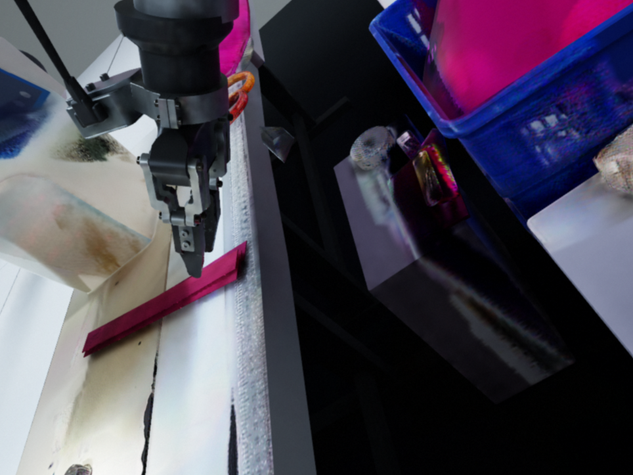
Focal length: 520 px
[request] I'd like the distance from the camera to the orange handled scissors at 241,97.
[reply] About 63.5 centimetres from the camera.
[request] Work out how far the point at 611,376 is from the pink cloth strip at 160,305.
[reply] That's roughly 82.9 centimetres.
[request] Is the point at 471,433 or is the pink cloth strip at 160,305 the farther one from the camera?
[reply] The point at 471,433 is the more distant one.
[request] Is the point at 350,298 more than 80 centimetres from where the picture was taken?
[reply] yes
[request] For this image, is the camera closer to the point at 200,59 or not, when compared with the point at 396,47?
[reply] yes
